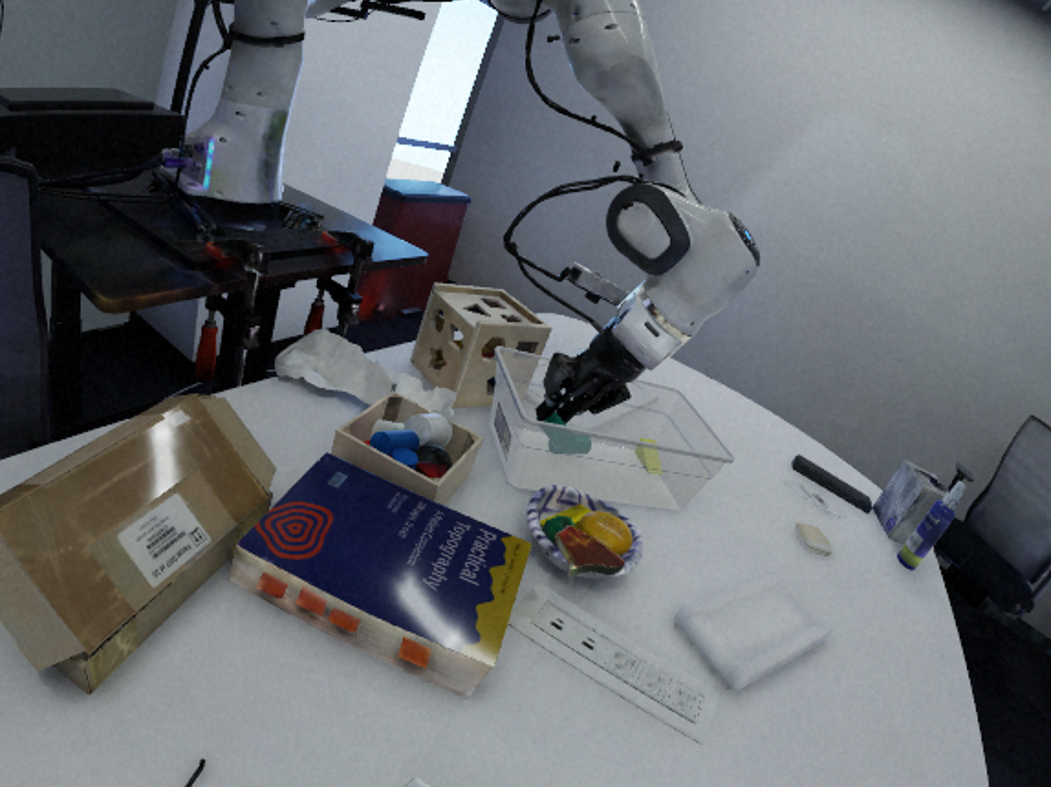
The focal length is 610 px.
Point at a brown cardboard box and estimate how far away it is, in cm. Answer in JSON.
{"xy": [125, 539], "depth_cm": 40.5}
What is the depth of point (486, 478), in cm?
78.0
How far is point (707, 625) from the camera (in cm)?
61.8
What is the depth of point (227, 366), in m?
0.91
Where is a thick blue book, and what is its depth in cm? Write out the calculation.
Position in the image: (403, 562)
Opposite edges: (262, 516), (507, 624)
Apparent span = √((507 − 262)² + (624 − 516)²) = 268 px
Real span ≈ 24.1 cm
Distance = focal length × real span / apparent span = 610 × 24.1 / 268 = 54.9 cm
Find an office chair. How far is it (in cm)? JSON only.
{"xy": [978, 579], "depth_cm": 153.1}
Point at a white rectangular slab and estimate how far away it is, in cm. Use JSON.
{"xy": [746, 625], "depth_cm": 64.4}
